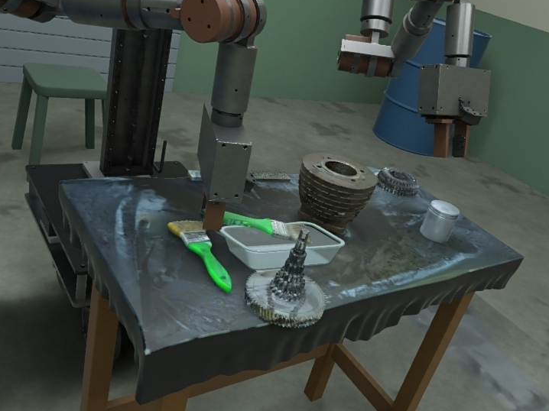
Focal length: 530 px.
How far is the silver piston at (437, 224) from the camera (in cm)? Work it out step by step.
Actual span: about 7.8 cm
Opposite edges: (431, 239), (447, 202)
Span in pixels = sqrt((447 - 431)^2 + (239 - 202)^2) = 40 px
Distance = focal length * actual span / span in pixels = 530 * 7.8 / 40 = 103.3 cm
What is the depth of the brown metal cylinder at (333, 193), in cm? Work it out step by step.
Actual span: about 12.1 cm
Opposite edges: (299, 177), (364, 207)
Span in pixels = sqrt((364 - 299)^2 + (207 - 177)^2) = 72 px
Distance = focal length * actual span / span in pixels = 530 * 12.1 / 72 = 89.1 cm
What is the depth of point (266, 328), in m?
0.675
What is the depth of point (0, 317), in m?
1.491
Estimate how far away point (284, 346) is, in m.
0.734
